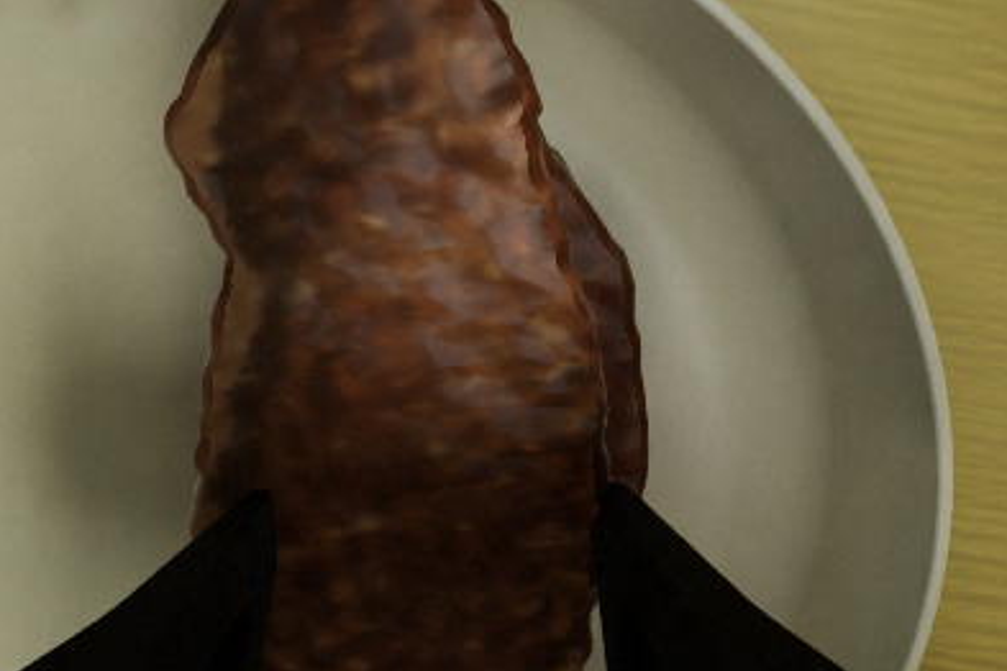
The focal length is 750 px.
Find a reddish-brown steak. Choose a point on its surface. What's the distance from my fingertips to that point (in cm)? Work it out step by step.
Where the fingertips would meet: at (435, 520), depth ~ 10.8 cm
Reddish-brown steak: at (362, 321), depth ~ 10.1 cm
Forward = object depth - fingertip depth = 10.1 - 10.8 = -0.7 cm
Right of the fingertips ~ -1.0 cm
Down from the fingertips ~ -2.9 cm
Straight-line distance = sqrt(forward**2 + right**2 + down**2) = sqrt((-0.7)**2 + (-1.0)**2 + (-2.9)**2) = 3.1 cm
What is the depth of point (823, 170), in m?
0.102
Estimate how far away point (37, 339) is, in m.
0.137
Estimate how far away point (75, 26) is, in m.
0.123
